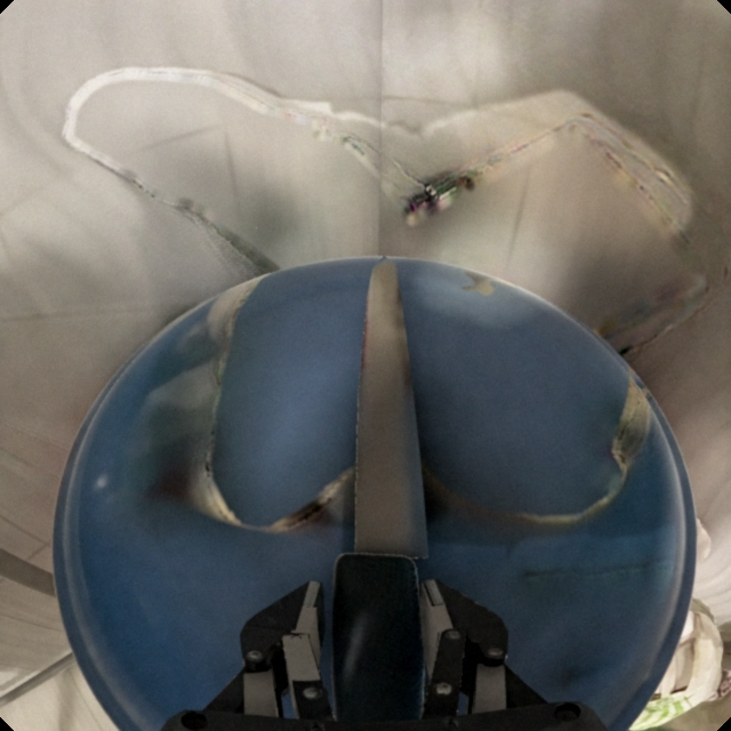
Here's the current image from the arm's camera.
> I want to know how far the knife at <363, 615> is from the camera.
11.1 centimeters.
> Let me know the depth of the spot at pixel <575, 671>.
10.4 centimeters.
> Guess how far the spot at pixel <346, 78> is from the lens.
35.0 centimeters.
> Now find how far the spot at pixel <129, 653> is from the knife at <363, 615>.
14.3 centimeters.
